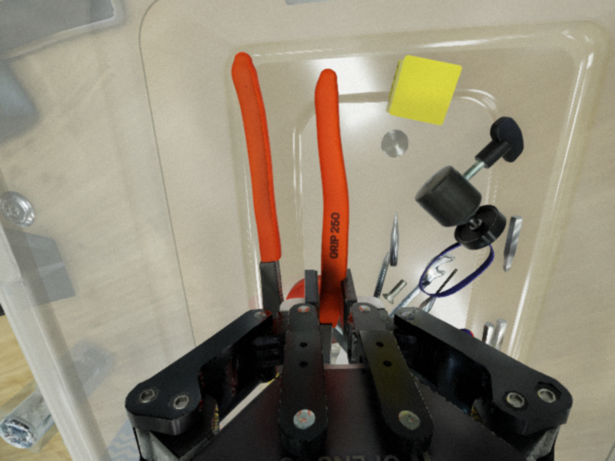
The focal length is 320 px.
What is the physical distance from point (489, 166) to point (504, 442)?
0.14 metres

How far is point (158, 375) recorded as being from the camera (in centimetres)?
9.9

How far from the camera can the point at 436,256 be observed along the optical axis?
0.700ft

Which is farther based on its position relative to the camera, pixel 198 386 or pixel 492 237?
pixel 492 237

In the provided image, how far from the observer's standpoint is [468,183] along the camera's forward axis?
0.584ft

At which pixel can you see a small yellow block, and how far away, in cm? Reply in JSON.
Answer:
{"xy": [410, 89], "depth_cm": 16.3}

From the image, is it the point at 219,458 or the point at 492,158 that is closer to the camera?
the point at 219,458

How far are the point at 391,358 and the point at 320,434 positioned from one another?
3.5 cm

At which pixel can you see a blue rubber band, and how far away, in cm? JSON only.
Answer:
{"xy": [476, 273], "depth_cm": 21.6}

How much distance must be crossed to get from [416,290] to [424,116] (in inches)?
4.79

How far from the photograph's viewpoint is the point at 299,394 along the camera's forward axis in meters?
0.09

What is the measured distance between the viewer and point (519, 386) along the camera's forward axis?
9.4 centimetres

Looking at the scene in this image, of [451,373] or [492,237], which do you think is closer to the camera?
[451,373]

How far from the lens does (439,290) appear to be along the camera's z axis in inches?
8.84

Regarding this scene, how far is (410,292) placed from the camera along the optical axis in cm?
23.1

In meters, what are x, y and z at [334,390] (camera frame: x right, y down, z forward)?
(0.008, 0.048, 0.096)

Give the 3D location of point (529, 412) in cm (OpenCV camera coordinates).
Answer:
(6.0, 4.9, 8.6)

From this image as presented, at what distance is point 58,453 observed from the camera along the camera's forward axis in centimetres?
39.1

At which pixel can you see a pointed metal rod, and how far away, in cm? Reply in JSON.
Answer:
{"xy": [378, 285], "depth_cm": 23.0}
